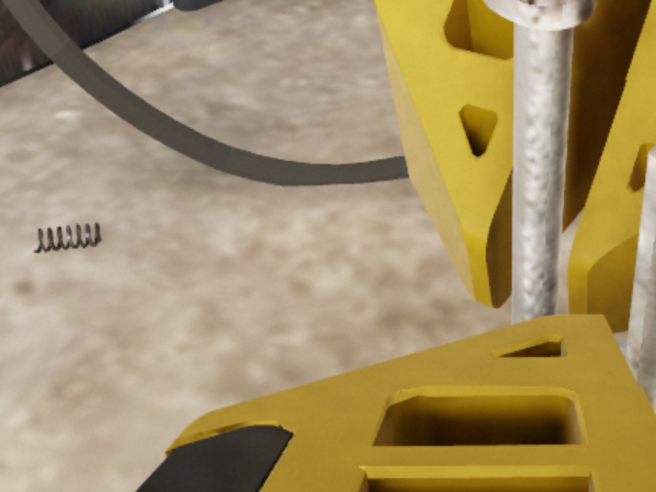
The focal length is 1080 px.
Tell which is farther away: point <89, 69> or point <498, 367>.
point <89, 69>

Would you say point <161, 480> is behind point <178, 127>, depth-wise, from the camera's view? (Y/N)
N

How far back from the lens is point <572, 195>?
14.0 centimeters

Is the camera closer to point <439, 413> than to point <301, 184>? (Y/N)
Y

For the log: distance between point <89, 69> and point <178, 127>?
2.0 centimeters

